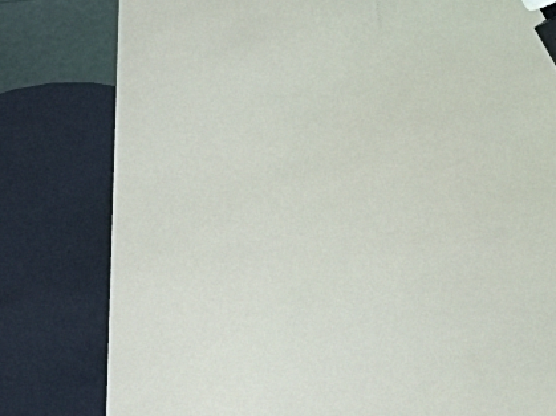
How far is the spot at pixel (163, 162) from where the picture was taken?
From where the picture was taken, the spot at pixel (163, 162) is about 104.8 centimetres away.
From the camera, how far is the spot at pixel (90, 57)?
From the lens, the spot at pixel (90, 57) is about 211.7 centimetres away.
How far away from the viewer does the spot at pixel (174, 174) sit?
The range from the camera to the spot at pixel (174, 174) is 104.3 centimetres.
